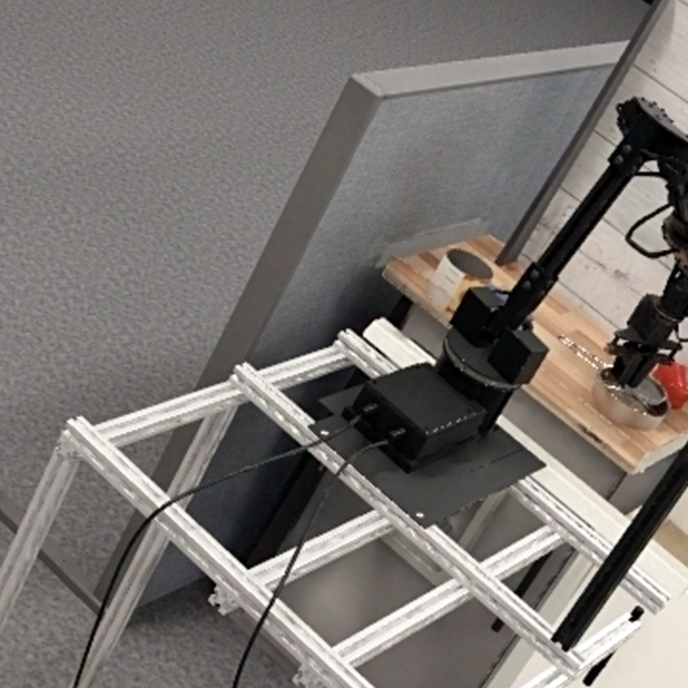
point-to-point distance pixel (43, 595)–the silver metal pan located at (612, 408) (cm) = 80
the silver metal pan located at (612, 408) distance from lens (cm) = 208
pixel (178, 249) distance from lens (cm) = 326
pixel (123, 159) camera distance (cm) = 346
